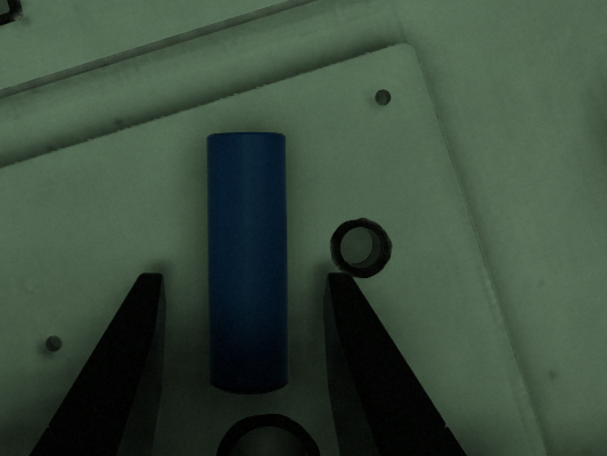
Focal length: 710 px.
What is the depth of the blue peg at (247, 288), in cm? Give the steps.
Real size ≈ 4.9 cm
Edges: (246, 132), (249, 394)
Apparent size = √((249 - 246)² + (394 - 132)²) = 262 px
Depth = focal length · real size / apparent size = 710 · 4.9 / 262 = 13.3 cm
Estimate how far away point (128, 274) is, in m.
0.15
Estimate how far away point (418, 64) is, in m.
0.15
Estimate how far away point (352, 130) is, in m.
0.15
